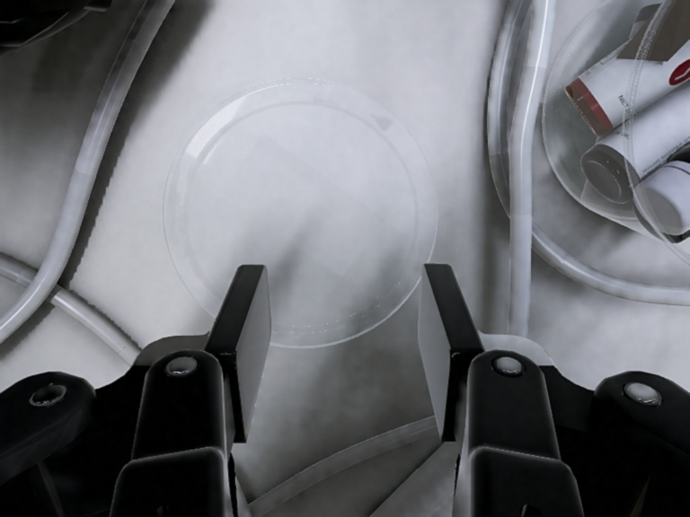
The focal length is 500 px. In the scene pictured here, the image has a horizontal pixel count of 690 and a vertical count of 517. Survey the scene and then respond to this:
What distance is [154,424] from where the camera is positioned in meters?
0.068

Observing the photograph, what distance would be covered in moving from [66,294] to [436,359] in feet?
0.582

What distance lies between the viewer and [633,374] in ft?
0.255

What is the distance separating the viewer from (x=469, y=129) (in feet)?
0.703

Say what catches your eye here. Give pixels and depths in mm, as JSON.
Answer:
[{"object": "grey power cord", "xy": [517, 207], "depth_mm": 185}, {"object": "clear plastic container", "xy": [589, 65], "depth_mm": 176}]

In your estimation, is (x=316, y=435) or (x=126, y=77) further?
(x=316, y=435)

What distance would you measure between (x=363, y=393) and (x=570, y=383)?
17.0 cm

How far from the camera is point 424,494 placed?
9.28 inches

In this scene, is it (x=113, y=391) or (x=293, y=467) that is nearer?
(x=113, y=391)

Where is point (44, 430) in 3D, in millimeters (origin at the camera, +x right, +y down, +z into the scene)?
(-41, 24, 68)

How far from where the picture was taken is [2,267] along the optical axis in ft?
0.673

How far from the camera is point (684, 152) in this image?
0.166m

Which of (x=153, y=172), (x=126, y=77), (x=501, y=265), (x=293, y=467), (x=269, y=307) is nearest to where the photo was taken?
(x=269, y=307)

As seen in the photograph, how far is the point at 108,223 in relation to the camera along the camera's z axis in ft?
0.697

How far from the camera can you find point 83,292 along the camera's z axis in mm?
219

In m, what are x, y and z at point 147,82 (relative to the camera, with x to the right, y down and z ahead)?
(-0.079, -0.071, 0.199)

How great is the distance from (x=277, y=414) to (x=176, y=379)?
6.97 inches
